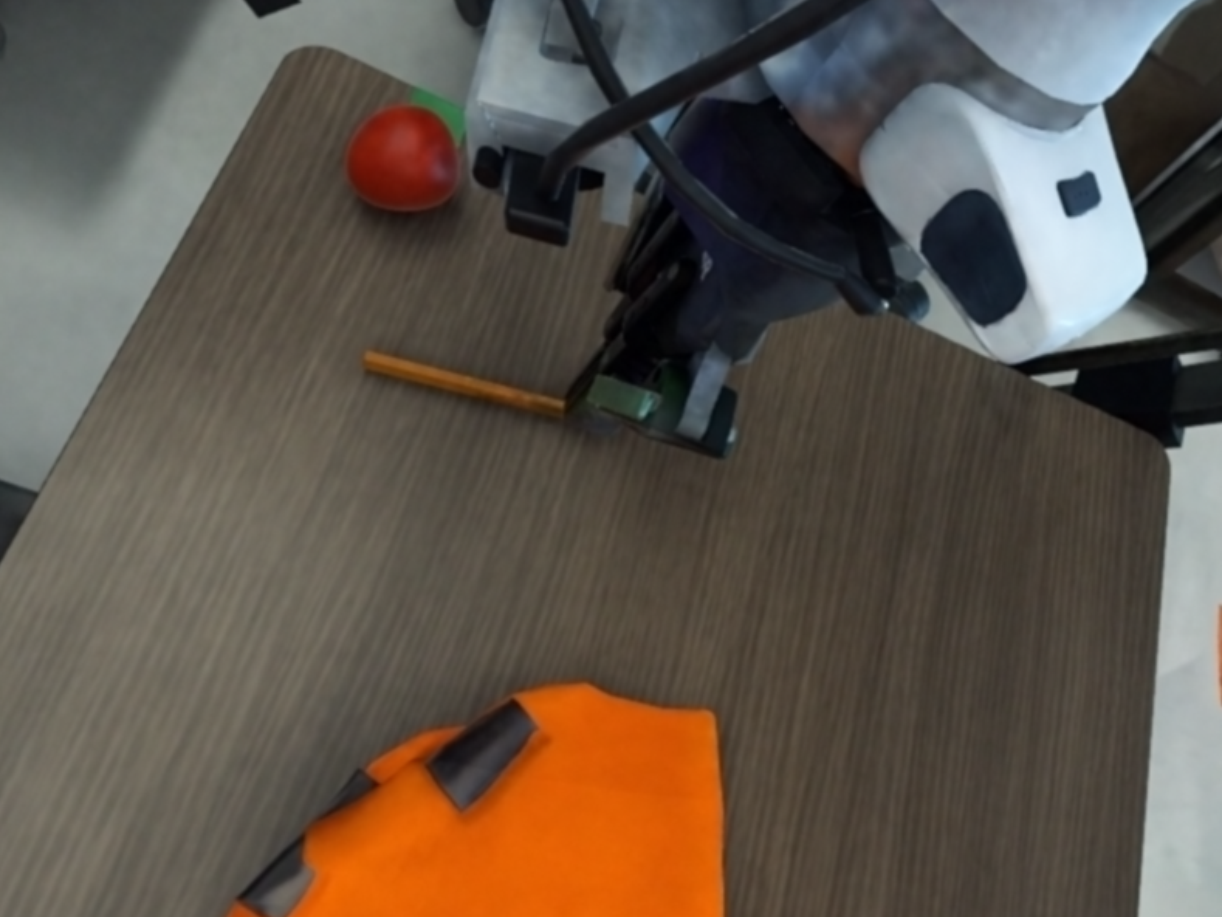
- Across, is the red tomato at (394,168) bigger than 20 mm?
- Yes
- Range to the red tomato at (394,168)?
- 408 mm
